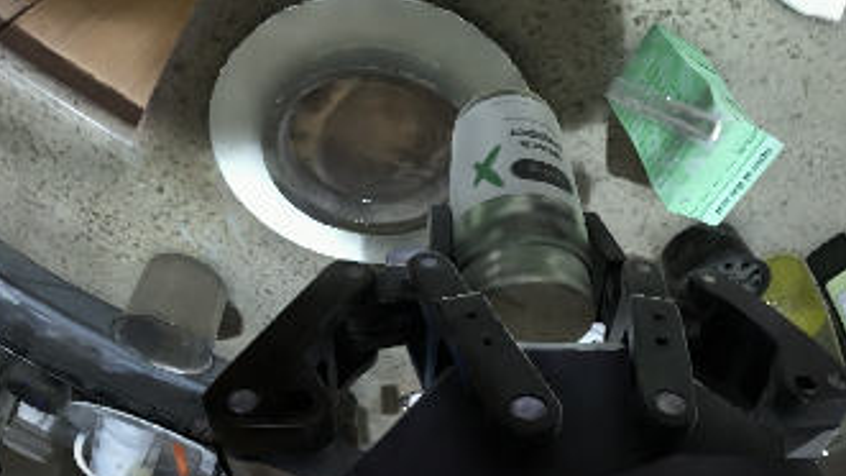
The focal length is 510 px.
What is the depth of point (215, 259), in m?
0.448
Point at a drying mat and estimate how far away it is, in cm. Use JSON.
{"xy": [85, 303], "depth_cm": 51.9}
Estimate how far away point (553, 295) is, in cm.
12.7
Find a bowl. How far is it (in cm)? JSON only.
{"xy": [315, 139], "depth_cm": 33.9}
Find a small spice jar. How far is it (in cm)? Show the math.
Pixel: (512, 159)
Edges: (449, 178), (571, 174)
Size in the image = sqrt((571 - 449)**2 + (178 - 174)**2) = 122 px
Actual size ~ 4.1 cm
Distance from the camera = focal length * actual size / size in the image = 510 * 4.1 / 122 = 17.1 cm
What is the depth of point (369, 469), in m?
0.073
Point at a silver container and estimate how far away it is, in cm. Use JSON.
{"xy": [157, 313], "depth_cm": 39.1}
